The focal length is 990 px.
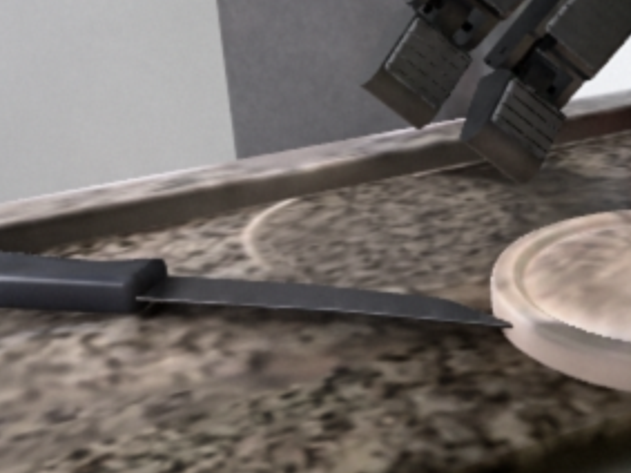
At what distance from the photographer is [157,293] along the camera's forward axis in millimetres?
263

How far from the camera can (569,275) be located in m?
0.24

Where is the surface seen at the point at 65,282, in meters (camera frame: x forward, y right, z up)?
(0.266, -0.065, -0.012)

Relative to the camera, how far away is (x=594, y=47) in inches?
11.24

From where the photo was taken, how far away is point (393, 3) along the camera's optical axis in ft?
1.42

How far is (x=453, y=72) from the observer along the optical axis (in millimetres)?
285

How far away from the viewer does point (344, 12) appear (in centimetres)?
44.7

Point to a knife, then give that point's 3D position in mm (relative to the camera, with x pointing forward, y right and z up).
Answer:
[36, 293], at (270, -74, -15)

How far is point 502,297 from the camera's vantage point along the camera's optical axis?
23.3 cm

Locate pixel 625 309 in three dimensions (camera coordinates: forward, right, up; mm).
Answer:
(220, 70, -16)

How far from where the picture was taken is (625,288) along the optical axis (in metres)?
0.23
